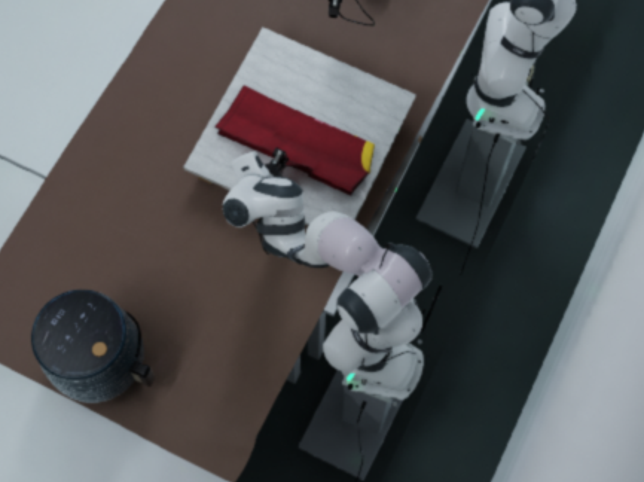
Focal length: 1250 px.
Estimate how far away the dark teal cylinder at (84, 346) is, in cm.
284.0
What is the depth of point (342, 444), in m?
3.800
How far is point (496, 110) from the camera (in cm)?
345.9
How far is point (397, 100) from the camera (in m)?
3.320
